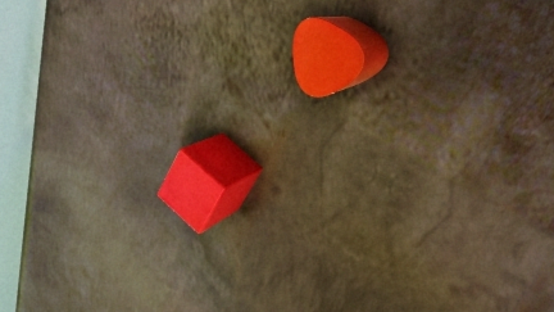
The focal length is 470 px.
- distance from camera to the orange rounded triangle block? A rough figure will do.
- 22 cm
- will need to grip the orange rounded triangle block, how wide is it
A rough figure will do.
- 5 cm
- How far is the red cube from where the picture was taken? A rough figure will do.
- 26 cm
